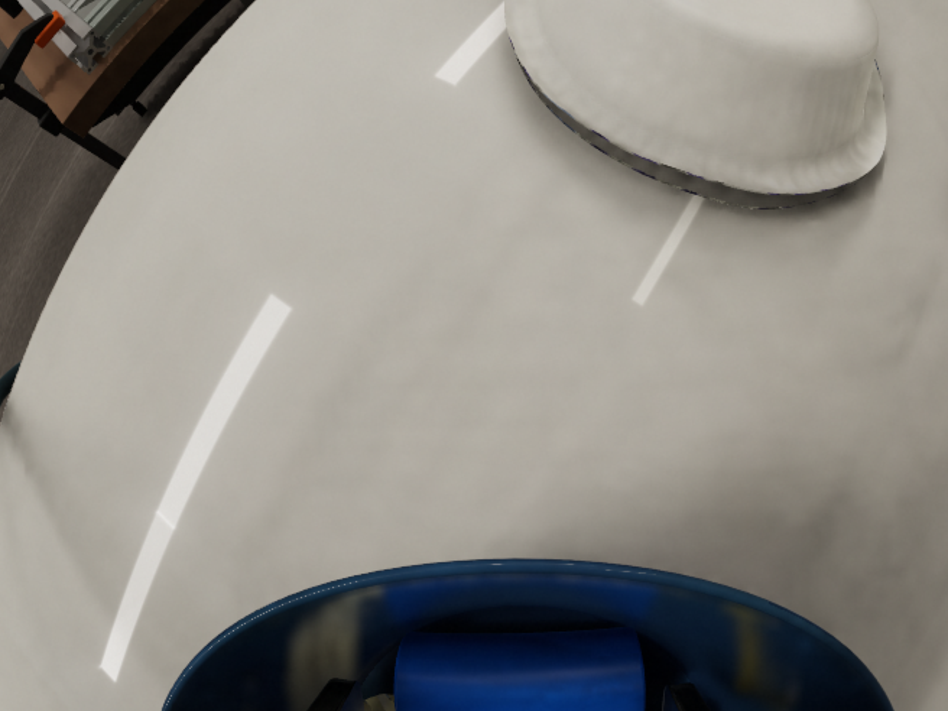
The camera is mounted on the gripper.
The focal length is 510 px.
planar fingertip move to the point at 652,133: Right: 4 centimetres, up: 16 centimetres.
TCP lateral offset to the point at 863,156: Right: 12 centimetres.
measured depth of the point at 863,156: 14 centimetres.
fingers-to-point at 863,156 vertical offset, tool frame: Up: 16 centimetres.
